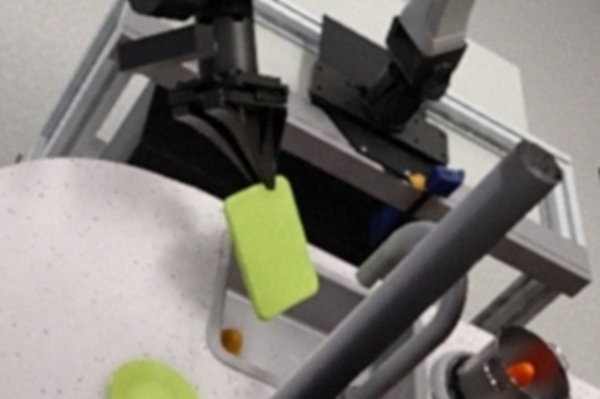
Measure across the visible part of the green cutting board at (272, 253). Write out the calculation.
Real span ≈ 11.9 cm
Endpoints: (252, 187), (289, 307)
Apparent span = √((289 − 252)² + (307 − 187)²) = 126 px
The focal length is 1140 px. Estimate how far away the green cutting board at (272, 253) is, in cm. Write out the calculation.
Depth = focal length × real span / apparent span = 1140 × 11.9 / 126 = 107.7 cm
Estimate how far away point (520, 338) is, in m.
1.172
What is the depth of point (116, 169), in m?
1.132
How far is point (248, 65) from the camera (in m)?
1.037
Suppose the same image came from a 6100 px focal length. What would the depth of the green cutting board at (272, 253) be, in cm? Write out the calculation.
Depth = focal length × real span / apparent span = 6100 × 11.9 / 126 = 576.1 cm
